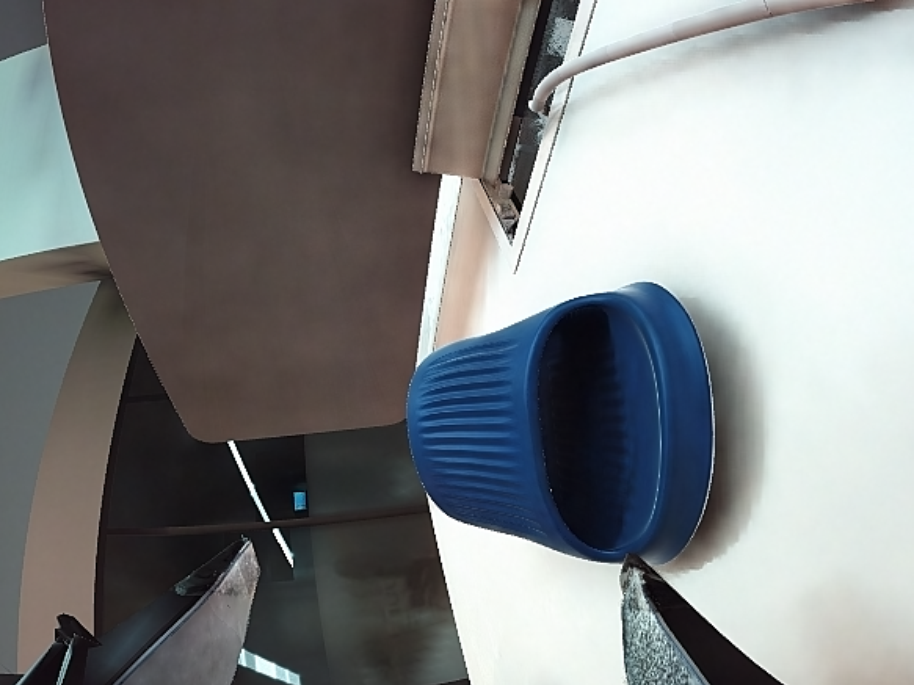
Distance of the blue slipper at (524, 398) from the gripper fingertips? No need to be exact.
about 8 centimeters
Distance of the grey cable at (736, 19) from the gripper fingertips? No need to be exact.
about 17 centimeters
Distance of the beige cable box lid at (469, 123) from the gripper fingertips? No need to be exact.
about 32 centimeters
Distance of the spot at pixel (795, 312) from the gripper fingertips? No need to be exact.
about 12 centimeters
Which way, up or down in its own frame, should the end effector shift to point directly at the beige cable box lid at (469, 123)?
up
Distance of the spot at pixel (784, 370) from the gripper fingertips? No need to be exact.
about 11 centimeters
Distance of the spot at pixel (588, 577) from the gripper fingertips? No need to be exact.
about 17 centimeters
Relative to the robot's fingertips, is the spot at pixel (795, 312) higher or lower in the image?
higher
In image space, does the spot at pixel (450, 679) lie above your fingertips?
no
